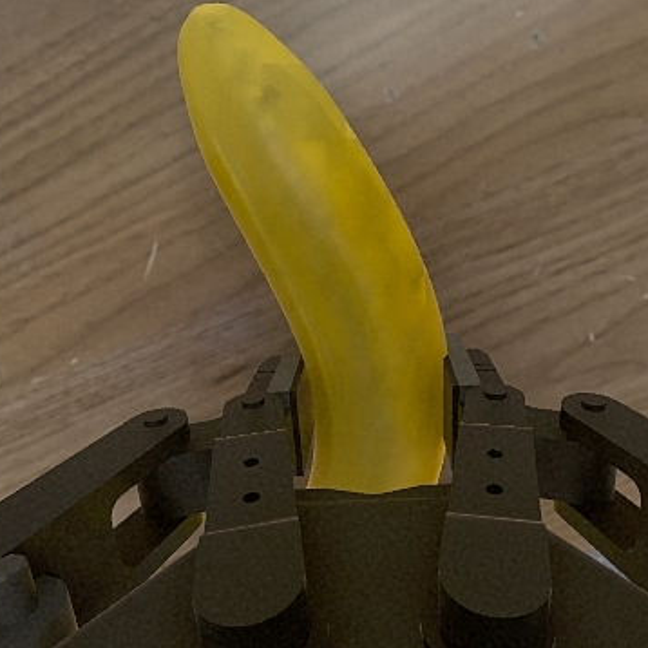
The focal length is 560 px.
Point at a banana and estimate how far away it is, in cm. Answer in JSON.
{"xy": [359, 339], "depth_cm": 12.4}
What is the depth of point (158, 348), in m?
0.193
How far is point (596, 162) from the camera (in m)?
0.175
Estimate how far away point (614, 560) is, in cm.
10.1
